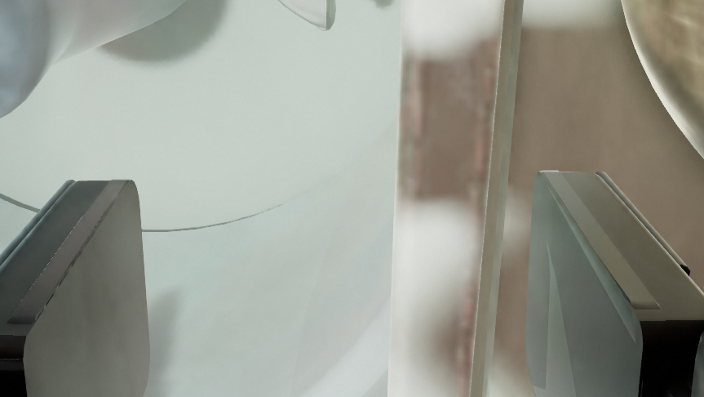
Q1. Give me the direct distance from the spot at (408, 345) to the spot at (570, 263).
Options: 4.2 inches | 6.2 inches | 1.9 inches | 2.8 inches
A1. 4.2 inches

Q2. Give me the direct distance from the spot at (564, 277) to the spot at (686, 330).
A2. 0.9 inches

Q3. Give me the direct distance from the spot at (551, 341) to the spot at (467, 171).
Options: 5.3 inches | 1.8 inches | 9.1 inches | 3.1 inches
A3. 3.1 inches

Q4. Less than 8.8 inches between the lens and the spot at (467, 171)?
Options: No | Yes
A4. Yes

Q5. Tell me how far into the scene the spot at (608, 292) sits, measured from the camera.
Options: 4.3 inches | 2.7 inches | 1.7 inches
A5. 2.7 inches

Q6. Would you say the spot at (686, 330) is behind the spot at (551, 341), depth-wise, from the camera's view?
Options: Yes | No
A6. No

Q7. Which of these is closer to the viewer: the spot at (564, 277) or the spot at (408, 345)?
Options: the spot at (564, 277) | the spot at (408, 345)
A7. the spot at (564, 277)

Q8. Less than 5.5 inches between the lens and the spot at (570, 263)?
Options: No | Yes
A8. Yes

